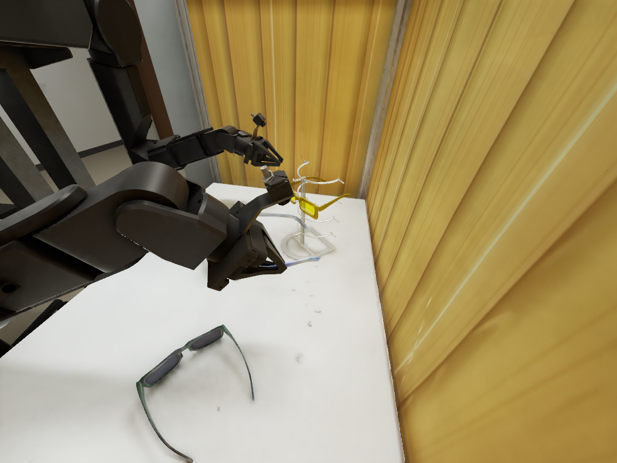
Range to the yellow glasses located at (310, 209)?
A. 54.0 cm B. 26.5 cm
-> A
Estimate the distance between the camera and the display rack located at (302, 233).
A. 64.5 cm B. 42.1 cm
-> A
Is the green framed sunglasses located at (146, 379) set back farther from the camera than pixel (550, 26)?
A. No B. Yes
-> B
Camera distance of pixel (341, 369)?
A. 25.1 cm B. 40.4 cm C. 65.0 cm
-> B
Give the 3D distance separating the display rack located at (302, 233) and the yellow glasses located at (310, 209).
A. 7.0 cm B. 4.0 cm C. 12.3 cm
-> C
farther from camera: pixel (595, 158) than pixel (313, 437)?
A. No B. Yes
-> A
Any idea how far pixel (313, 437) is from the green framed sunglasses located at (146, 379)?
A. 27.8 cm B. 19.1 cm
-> A
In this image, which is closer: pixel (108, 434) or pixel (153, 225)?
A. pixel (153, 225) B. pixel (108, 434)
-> A
